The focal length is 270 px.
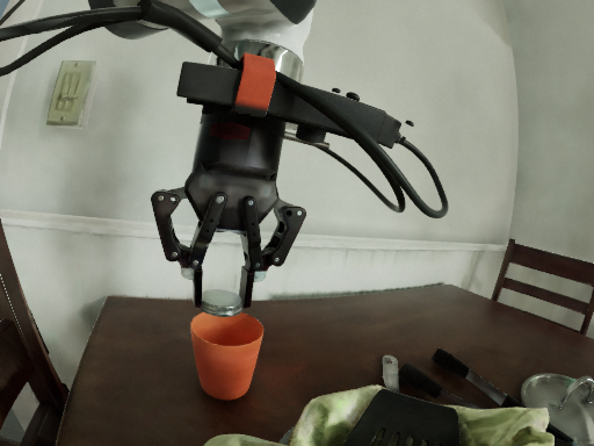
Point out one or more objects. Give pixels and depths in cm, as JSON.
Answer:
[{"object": "utensils", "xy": [497, 395], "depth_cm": 24.0}, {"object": "orange cup", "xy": [237, 352], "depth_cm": 22.6}, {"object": "chair", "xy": [536, 258], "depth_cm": 70.7}]

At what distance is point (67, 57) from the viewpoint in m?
0.31

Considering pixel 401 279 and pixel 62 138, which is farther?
pixel 401 279

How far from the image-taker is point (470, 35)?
0.77 metres

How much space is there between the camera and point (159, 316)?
390 millimetres

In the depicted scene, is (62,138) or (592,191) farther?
(592,191)

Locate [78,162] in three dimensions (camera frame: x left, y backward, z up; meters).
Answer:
(0.391, -0.365, 0.109)

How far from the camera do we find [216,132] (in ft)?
0.62

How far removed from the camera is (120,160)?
0.40 metres

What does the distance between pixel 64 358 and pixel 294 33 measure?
69.7 cm

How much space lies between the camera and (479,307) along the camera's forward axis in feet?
2.00

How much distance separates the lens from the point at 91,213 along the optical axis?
391 mm

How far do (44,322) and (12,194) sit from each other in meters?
0.26

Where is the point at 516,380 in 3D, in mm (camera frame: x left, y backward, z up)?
(-350, -278, -250)

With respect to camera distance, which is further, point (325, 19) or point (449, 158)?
point (449, 158)

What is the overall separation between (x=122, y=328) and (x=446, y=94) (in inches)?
40.28

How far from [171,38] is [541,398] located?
2.813ft

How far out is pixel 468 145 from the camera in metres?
0.81
